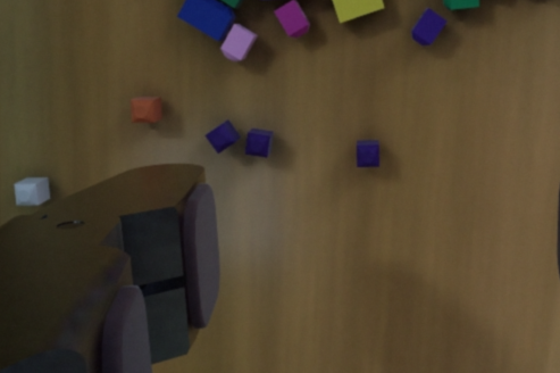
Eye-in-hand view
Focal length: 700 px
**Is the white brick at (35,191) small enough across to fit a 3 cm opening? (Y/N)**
Y

